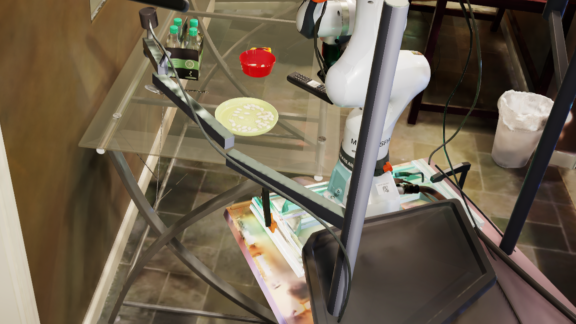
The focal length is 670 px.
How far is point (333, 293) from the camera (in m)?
1.19
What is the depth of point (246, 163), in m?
1.20
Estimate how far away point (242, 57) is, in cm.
219.6
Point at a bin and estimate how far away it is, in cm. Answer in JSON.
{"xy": [514, 150], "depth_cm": 305.4}
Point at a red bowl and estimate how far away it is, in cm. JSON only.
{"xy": [265, 59], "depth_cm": 222.2}
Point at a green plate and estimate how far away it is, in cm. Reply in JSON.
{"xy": [228, 107], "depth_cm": 200.4}
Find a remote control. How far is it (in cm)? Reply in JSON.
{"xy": [317, 90], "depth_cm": 207.8}
